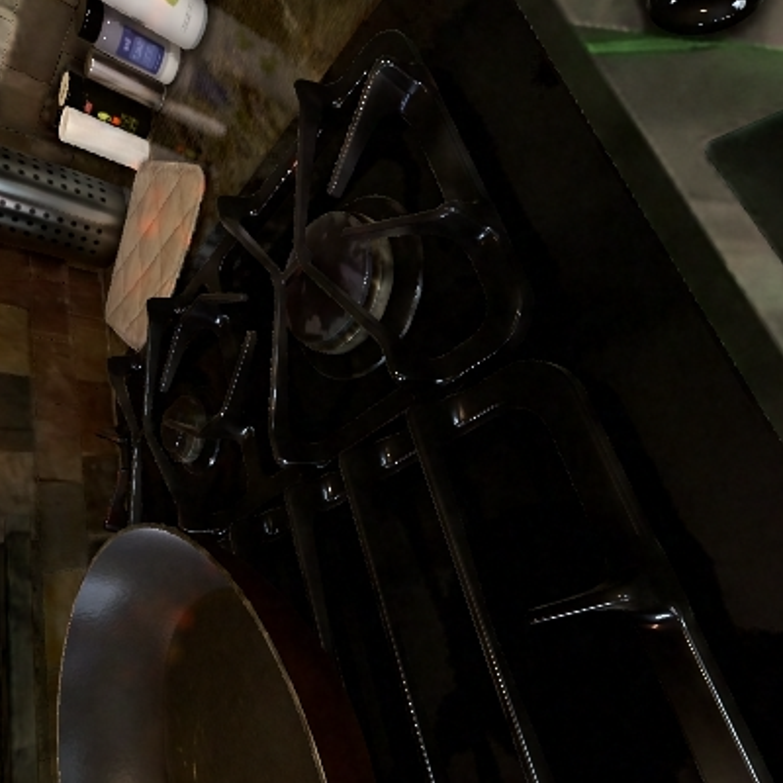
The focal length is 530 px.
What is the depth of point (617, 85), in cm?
23.8
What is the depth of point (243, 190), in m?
0.48
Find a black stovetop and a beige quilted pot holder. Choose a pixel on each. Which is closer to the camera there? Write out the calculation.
Black stovetop: at (384, 61), depth ≈ 27.6 cm
Beige quilted pot holder: at (159, 259), depth ≈ 58.4 cm
Compare the depths: 27.6 < 58.4
Closer to the camera: black stovetop
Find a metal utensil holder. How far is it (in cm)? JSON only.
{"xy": [65, 224], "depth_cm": 65.7}
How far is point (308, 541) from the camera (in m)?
0.30
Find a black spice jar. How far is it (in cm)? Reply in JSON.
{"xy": [114, 106], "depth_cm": 62.0}
